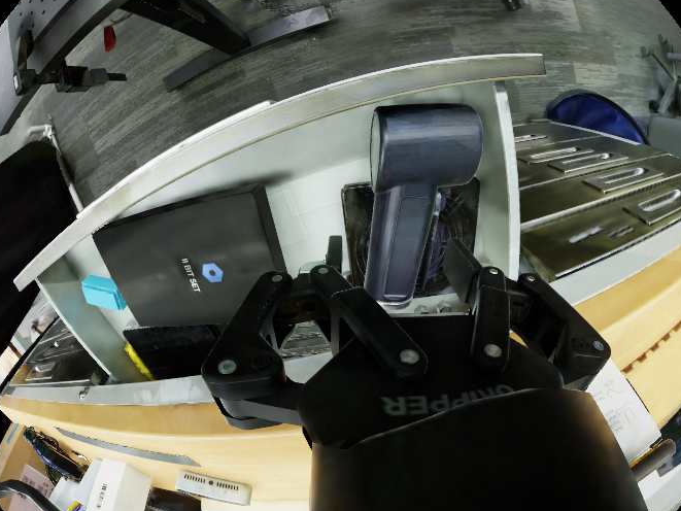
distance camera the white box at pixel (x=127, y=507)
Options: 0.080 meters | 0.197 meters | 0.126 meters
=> 0.197 meters
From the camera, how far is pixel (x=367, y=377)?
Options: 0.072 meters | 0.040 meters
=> 0.072 meters
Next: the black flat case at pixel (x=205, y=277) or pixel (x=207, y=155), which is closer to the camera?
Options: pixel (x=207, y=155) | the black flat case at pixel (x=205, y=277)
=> pixel (x=207, y=155)
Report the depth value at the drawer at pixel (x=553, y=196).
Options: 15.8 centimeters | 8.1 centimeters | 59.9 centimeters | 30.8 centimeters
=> 30.8 centimeters
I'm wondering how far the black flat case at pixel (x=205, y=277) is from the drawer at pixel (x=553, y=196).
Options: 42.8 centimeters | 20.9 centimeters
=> 42.8 centimeters
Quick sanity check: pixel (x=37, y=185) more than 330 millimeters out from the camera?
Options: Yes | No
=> Yes
